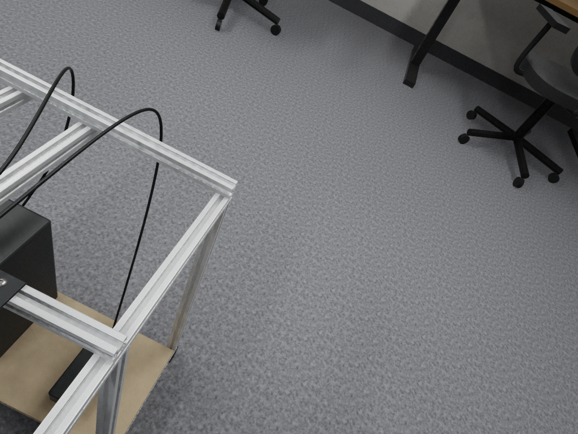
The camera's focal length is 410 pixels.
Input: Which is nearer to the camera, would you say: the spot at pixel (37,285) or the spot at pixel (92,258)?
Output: The spot at pixel (37,285) is closer.
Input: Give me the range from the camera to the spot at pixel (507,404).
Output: Around 1.230 m.
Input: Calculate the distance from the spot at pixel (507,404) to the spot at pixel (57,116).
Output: Somewhere around 1.684 m.
